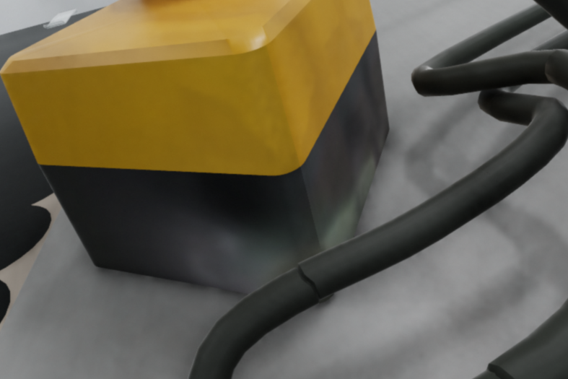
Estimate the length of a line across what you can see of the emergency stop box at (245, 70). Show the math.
Physical size: about 9.2 cm
Edge pixels: (45, 178), (370, 3)
Size in the image = sqrt((370 - 45)^2 + (178 - 3)^2) = 369 px
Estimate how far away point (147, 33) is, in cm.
9.4
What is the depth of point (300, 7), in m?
0.090
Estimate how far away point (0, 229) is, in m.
0.164
